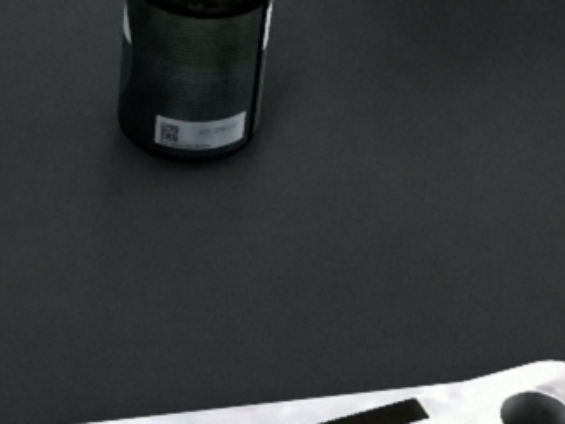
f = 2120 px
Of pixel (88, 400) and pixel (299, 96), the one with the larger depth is pixel (299, 96).
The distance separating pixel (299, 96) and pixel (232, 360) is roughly 185 millimeters.
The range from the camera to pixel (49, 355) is 846 millimeters.
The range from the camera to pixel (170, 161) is 947 millimeters.
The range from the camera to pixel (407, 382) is 854 millimeters.
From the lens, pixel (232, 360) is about 854 millimeters away.
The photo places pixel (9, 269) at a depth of 883 millimeters.
